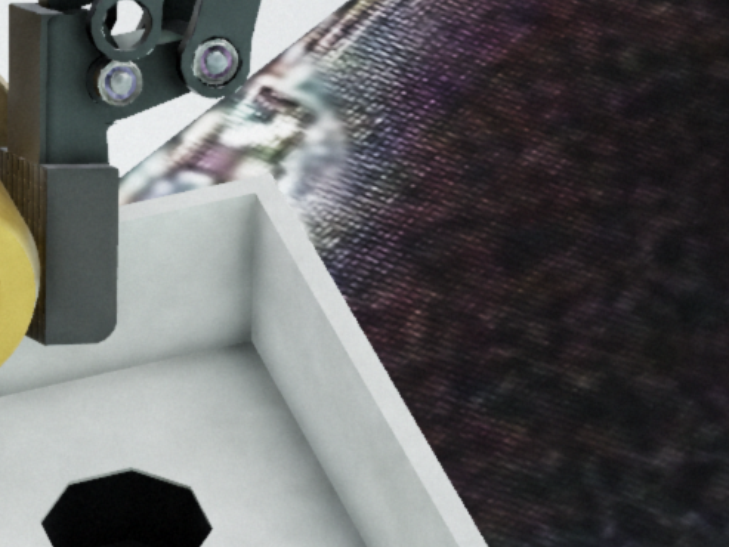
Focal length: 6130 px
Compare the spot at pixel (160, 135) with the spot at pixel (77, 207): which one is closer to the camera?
the spot at pixel (77, 207)

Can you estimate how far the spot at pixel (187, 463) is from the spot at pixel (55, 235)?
about 77 mm

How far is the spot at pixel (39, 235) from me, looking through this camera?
about 618 mm

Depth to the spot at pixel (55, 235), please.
about 617 mm

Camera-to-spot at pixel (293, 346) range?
about 690 mm

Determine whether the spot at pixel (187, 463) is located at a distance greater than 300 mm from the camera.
yes

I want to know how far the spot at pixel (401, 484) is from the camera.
about 662 mm

